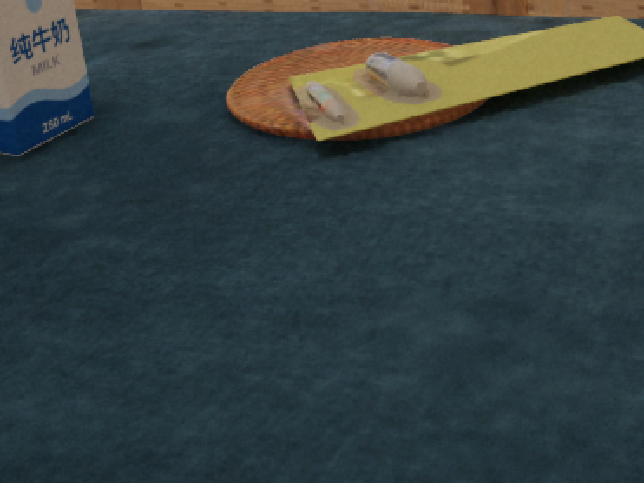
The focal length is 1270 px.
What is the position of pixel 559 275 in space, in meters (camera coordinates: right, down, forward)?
(0.100, 0.014, 0.532)

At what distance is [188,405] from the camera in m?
0.47

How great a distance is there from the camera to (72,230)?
0.62 metres

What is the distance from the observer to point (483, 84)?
0.71 m

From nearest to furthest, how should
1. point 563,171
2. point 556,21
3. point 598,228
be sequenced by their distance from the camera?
point 598,228, point 563,171, point 556,21

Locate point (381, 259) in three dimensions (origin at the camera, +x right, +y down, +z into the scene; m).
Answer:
(0.026, 0.008, 0.560)

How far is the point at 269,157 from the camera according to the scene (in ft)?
2.22

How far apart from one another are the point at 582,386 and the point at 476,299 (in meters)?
0.08

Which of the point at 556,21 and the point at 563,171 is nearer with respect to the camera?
the point at 563,171

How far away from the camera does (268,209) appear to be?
2.029 ft

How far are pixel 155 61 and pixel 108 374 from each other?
388 mm

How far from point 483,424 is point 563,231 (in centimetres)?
15.2

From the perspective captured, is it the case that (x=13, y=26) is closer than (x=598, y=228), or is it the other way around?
(x=598, y=228)

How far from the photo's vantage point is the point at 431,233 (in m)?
0.58

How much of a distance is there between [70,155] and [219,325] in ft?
0.74

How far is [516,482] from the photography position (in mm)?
412

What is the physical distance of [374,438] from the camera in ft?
1.45

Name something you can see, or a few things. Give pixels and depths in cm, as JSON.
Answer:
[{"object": "yellow card", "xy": [445, 79], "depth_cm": 72.8}]
